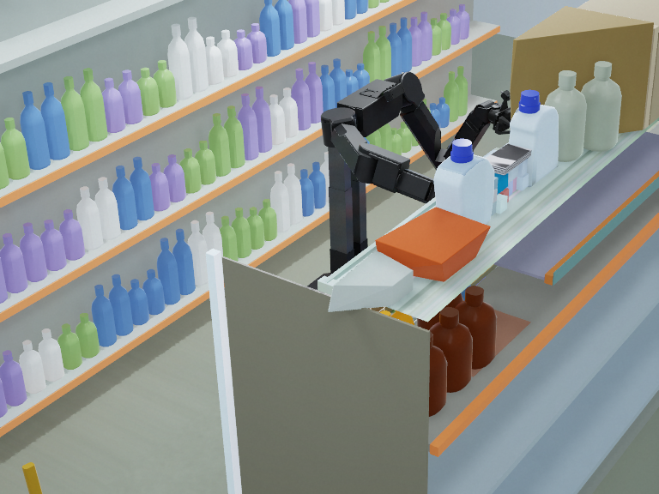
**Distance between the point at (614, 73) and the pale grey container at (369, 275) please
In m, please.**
Best guess: 1.21 meters.

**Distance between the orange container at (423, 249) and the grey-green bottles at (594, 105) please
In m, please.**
Best guess: 0.93 meters.

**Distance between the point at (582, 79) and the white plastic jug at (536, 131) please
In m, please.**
Best guess: 0.36 meters.

